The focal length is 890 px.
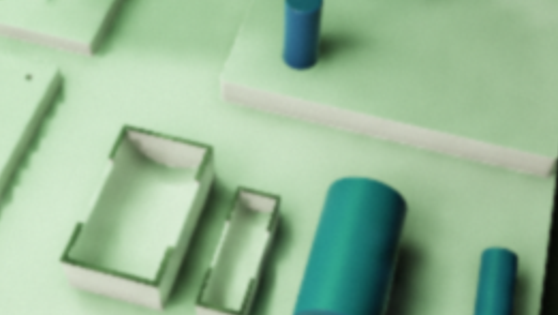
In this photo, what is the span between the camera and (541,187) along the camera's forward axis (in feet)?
1.245

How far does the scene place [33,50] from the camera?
0.417 m

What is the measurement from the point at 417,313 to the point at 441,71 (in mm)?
113

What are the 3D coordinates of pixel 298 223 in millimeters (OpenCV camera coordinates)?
(8, 27, 368)

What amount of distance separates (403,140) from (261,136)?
6.2 cm

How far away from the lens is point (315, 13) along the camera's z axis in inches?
14.53

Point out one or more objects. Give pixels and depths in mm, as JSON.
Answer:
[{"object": "thin blue cylinder", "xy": [497, 260], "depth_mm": 343}, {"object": "thick blue cylinder", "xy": [347, 260], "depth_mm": 322}, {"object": "blue peg", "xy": [300, 9], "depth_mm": 367}]

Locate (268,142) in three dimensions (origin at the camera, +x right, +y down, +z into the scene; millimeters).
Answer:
(-5, -7, 390)

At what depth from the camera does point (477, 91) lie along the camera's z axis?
0.391 metres

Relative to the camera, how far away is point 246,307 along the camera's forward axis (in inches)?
13.29

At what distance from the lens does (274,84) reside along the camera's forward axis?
0.391 meters

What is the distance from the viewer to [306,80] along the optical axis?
1.287ft

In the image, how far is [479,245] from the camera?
1.192ft
